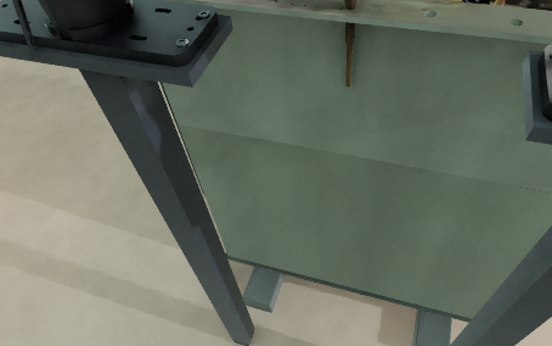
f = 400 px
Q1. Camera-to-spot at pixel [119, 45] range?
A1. 31.2 centimetres.

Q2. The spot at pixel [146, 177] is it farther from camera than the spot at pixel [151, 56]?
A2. Yes.

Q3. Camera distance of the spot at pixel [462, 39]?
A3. 42.9 centimetres.

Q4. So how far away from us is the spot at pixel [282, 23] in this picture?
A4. 48.8 centimetres.

